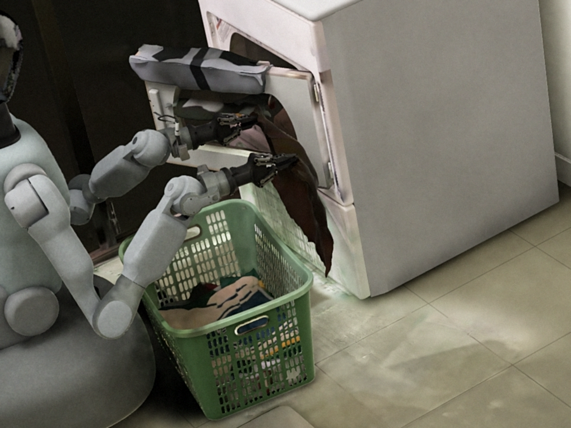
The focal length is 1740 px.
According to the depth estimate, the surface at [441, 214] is 4.93 m from the camera.
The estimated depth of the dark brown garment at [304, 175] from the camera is 4.32 m.
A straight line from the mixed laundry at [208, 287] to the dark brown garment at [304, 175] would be 0.75 m long.
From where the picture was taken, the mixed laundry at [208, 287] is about 4.95 m away.
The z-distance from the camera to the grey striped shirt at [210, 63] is 4.68 m.
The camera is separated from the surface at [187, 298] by 4.94 m.
